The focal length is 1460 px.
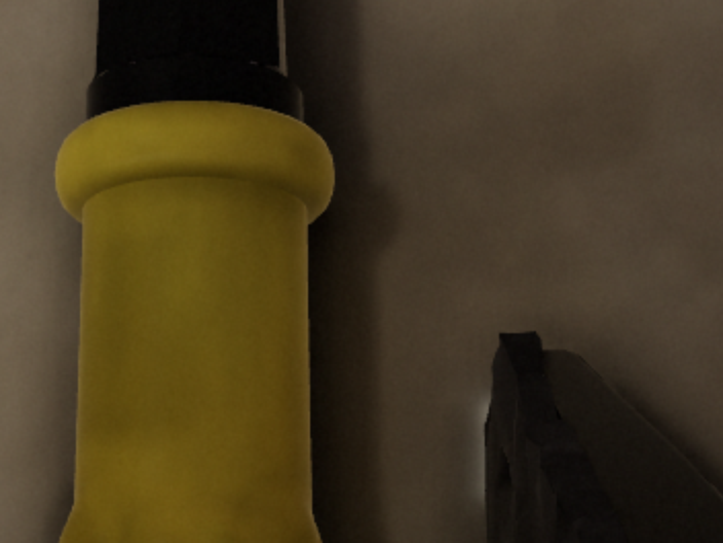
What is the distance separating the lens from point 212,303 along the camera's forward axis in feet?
0.290

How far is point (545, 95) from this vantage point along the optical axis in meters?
0.101

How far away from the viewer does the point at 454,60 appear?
0.104m

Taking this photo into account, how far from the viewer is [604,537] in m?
0.063

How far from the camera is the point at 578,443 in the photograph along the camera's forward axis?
2.84 inches

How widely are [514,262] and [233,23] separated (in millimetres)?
25

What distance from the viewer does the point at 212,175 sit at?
0.090 m

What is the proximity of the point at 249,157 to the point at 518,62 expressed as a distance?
0.075 feet

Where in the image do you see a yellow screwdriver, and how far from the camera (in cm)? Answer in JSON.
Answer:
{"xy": [208, 85], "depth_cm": 9.2}

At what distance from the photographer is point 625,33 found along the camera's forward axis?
100 mm

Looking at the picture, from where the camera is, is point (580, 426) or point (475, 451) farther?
point (475, 451)

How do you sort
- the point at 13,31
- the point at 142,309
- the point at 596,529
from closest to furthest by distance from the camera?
the point at 596,529 < the point at 142,309 < the point at 13,31

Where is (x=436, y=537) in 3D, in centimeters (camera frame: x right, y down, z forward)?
(0.5, 1.8, 9.6)

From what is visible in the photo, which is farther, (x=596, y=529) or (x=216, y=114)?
(x=216, y=114)

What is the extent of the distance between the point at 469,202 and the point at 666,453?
0.032 metres

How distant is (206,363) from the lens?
8.7cm

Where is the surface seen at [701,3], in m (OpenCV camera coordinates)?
(0.023, -0.018, 0.099)
